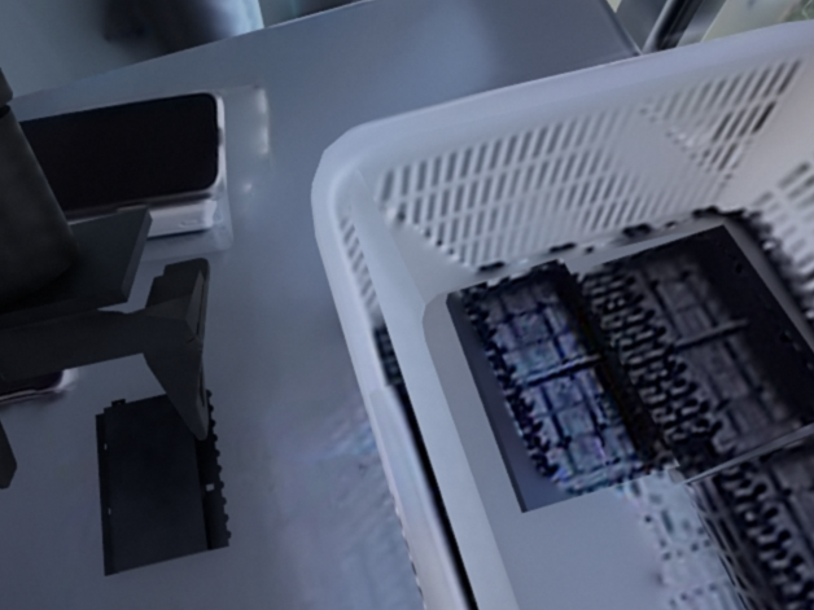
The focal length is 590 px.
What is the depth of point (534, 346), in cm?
33.5
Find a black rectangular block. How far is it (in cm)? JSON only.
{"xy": [167, 460], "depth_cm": 32.8}
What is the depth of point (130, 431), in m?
0.335
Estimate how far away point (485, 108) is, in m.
0.277
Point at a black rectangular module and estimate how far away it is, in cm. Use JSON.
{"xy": [685, 358], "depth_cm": 32.8}
